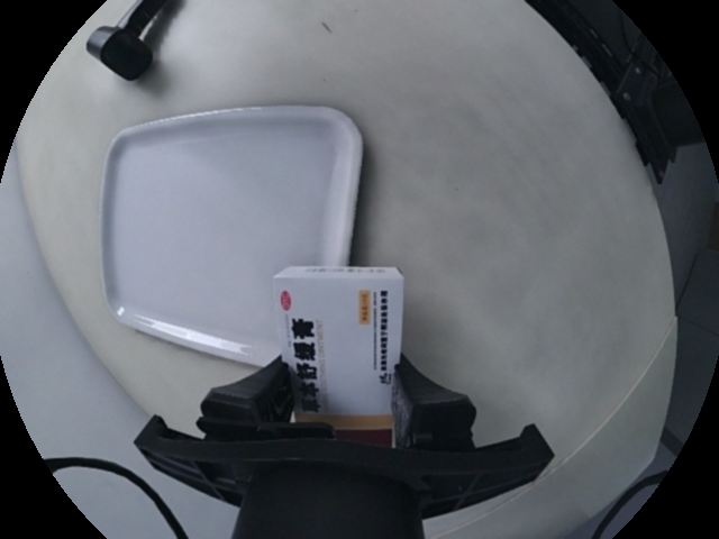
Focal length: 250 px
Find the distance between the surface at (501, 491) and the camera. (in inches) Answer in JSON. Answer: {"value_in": 2.4}
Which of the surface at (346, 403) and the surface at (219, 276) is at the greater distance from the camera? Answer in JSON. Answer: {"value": "surface at (219, 276)"}
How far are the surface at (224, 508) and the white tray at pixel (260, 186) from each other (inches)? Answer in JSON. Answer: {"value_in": 15.7}
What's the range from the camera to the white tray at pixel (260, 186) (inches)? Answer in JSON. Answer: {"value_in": 6.5}
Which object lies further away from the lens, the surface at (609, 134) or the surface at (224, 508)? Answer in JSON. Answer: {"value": "surface at (224, 508)"}
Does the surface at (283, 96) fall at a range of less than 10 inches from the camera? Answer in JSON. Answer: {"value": true}
